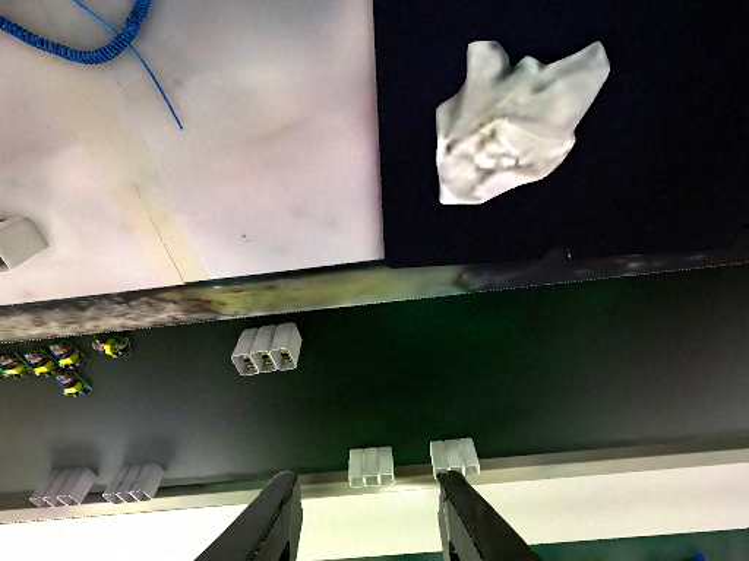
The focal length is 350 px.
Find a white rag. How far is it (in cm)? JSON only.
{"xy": [495, 111], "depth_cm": 29.4}
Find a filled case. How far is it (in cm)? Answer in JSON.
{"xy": [243, 344], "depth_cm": 43.5}
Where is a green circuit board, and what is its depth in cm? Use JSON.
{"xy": [76, 386], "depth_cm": 49.9}
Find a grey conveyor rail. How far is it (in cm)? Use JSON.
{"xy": [372, 287], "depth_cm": 40.4}
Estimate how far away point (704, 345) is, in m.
0.496
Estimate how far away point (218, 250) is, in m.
0.374
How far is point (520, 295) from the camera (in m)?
0.441
